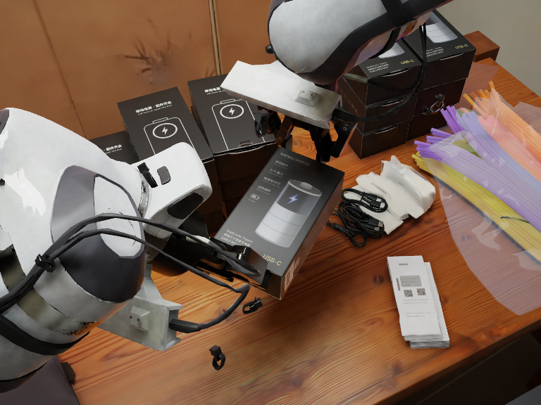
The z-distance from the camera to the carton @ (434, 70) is 961 millimetres.
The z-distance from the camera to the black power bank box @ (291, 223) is 702 millimetres.
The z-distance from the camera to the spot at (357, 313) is 841 millimetres.
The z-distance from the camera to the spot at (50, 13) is 1294 millimetres.
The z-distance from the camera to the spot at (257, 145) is 823 millimetres.
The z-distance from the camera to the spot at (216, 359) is 377 millimetres.
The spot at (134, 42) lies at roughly 1339 millimetres from the camera.
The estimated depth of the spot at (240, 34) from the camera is 1327 millimetres.
